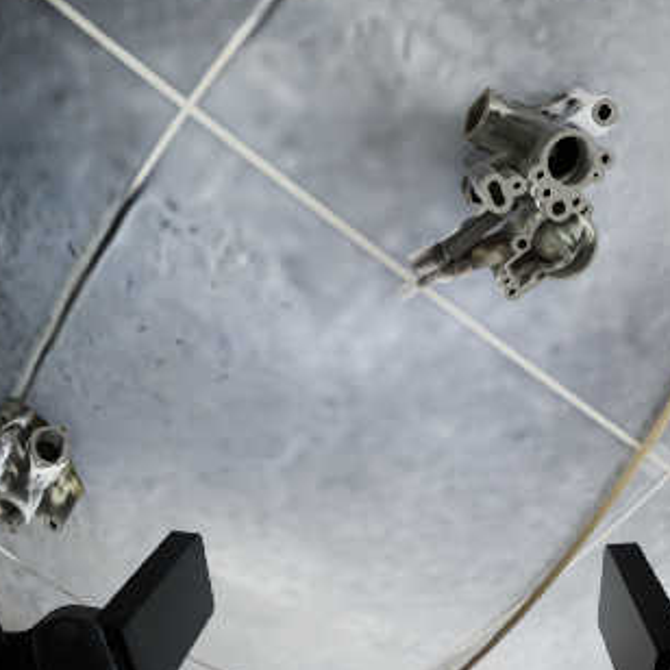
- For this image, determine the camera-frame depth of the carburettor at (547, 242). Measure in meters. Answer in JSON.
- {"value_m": 0.305}
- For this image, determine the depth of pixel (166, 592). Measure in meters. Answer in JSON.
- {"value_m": 0.110}
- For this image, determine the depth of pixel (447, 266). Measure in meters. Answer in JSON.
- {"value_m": 0.297}
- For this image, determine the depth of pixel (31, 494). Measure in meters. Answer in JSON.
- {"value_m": 0.368}
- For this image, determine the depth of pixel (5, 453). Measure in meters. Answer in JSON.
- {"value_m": 0.352}
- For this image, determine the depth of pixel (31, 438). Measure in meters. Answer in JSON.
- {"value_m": 0.366}
